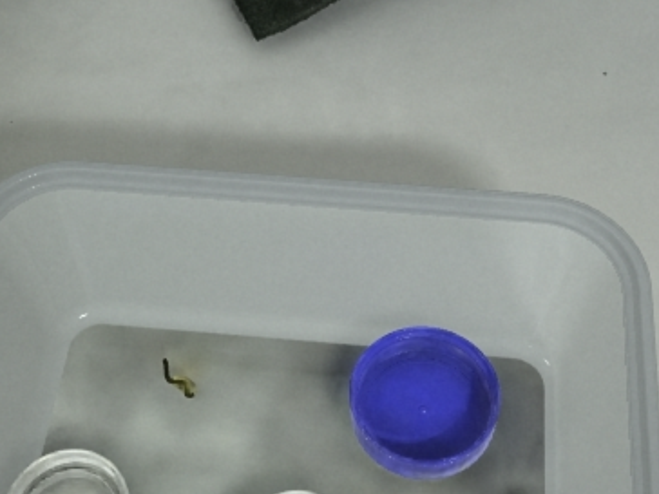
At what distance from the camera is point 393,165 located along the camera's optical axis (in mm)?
397

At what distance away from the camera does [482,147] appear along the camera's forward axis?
15.77 inches

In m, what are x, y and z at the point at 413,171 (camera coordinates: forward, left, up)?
(0.396, -0.026, 0.024)

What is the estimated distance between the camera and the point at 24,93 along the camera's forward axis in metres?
0.416

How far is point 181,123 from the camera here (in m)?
0.408

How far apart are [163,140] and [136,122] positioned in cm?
1.2

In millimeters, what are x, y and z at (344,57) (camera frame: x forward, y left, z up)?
(423, -5, 64)

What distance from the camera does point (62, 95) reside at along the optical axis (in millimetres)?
416

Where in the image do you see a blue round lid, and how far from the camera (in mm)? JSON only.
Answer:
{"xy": [453, 391], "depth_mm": 349}

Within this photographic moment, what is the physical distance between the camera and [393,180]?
0.394m

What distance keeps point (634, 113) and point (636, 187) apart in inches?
1.18

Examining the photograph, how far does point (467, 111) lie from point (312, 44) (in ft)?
0.195

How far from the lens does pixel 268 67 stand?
0.421 meters

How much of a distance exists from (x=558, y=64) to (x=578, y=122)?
0.083 ft

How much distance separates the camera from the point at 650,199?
1.274 ft
